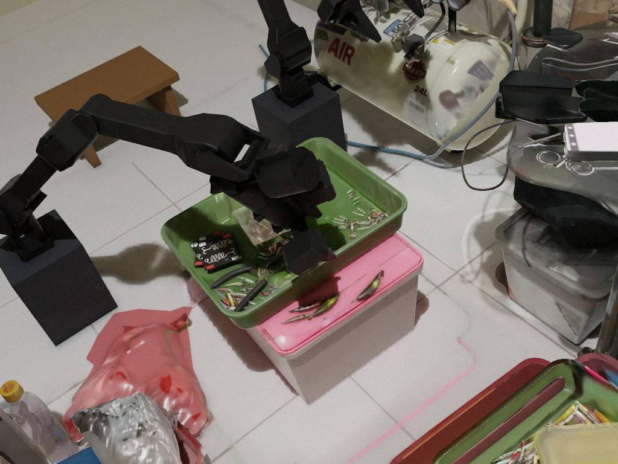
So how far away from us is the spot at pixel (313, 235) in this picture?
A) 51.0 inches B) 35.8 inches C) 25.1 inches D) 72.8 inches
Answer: B
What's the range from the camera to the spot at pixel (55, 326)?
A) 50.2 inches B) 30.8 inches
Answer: A
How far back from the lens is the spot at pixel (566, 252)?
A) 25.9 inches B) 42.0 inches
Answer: B
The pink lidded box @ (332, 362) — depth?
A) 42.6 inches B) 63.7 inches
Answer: A
